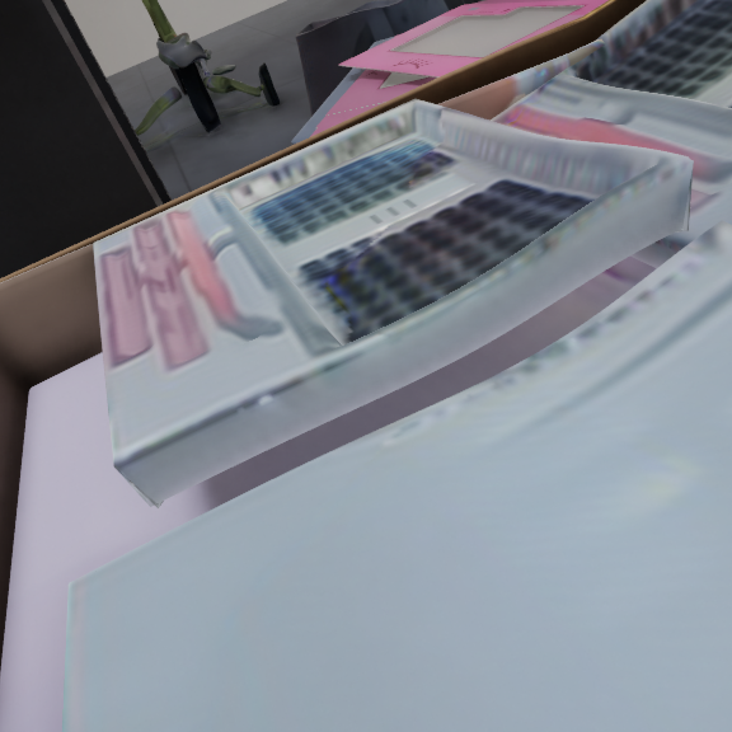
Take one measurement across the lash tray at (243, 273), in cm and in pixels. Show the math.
True size ≈ 14.7 cm
Opposite edges: (105, 385), (599, 142)
Size in pixels = √((599 − 105)² + (385 − 142)²) = 551 px
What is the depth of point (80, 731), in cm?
10.7
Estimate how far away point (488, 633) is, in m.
0.097
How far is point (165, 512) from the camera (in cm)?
17.8
